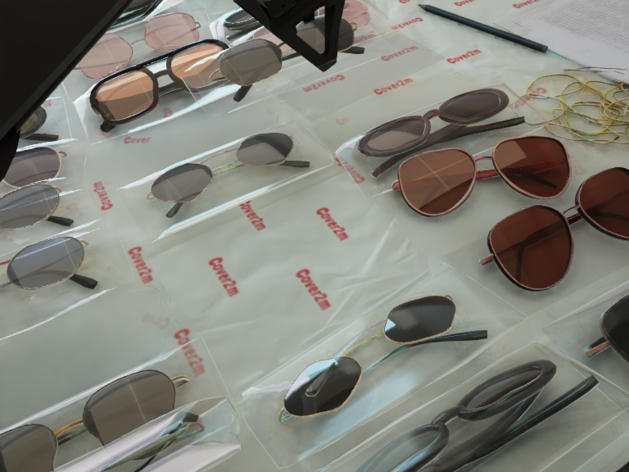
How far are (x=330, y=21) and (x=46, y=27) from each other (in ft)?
1.000

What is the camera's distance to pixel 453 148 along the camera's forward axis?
48.0 cm

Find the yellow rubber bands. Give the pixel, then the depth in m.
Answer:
(557, 117), 0.545 m

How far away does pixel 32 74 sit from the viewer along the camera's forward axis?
0.626 feet

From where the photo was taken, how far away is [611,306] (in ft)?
1.209

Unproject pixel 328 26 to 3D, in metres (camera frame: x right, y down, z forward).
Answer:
(0.011, -0.164, 0.477)

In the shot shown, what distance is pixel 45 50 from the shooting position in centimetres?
19.7

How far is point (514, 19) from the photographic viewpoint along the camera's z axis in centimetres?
68.5

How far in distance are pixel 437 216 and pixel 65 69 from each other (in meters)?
0.316

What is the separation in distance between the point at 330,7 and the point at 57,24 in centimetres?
29.5

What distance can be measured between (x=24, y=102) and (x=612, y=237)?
0.387 metres

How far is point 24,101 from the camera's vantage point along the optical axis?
18.6 cm

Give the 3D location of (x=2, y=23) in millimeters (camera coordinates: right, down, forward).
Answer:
(-95, -65, 186)

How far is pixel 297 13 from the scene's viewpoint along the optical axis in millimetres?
437

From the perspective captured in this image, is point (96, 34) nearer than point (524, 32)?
Yes

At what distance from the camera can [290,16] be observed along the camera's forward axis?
1.431 ft

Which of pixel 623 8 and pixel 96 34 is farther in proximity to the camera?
pixel 623 8

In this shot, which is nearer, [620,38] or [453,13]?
[620,38]

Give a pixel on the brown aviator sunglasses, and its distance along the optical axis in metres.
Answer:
(539, 169), 0.474 metres
